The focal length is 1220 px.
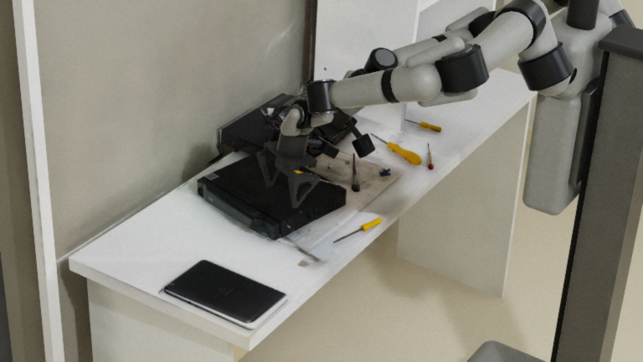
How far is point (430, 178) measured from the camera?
2.868 metres

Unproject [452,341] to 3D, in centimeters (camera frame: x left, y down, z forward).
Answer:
(-37.8, 46.3, 352.2)

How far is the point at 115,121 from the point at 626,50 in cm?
106.6

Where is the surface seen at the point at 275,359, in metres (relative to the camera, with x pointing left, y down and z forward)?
(0.128, 0.501, 3.423)

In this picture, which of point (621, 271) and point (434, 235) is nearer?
point (621, 271)

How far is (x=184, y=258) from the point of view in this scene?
8.381 ft

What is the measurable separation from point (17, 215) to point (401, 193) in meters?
0.860

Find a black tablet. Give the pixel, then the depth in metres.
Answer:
(232, 290), 2.445 metres

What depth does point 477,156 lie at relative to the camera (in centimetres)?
353.2

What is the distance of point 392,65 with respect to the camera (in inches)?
104.01

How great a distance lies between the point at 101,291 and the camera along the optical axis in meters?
2.569

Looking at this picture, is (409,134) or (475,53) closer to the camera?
(475,53)

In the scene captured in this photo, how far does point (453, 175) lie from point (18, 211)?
4.876ft

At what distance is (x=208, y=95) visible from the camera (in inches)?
113.46

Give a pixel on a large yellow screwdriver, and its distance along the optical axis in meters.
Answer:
(412, 157), 2.903 meters

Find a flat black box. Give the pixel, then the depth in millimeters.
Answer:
(244, 209), 2634 millimeters

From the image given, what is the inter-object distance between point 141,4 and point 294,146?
473 millimetres

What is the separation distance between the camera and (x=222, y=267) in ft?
8.239

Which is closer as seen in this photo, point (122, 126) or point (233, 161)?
point (122, 126)

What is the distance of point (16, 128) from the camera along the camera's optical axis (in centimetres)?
242.2
